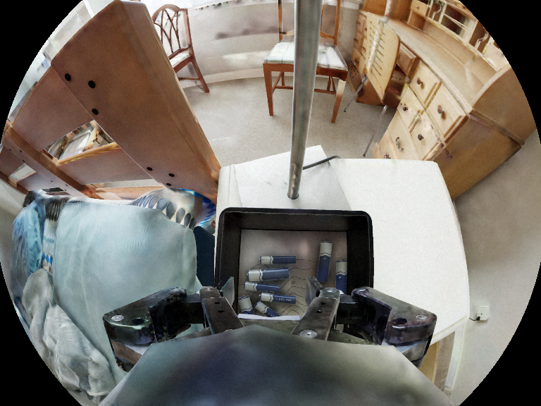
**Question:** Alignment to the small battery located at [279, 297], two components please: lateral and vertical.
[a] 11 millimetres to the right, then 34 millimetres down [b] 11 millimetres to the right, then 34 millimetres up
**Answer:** [a]

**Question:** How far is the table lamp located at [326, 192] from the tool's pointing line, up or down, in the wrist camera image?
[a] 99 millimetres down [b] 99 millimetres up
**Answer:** [b]

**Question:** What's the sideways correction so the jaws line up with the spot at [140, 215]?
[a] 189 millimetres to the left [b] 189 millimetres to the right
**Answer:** [a]

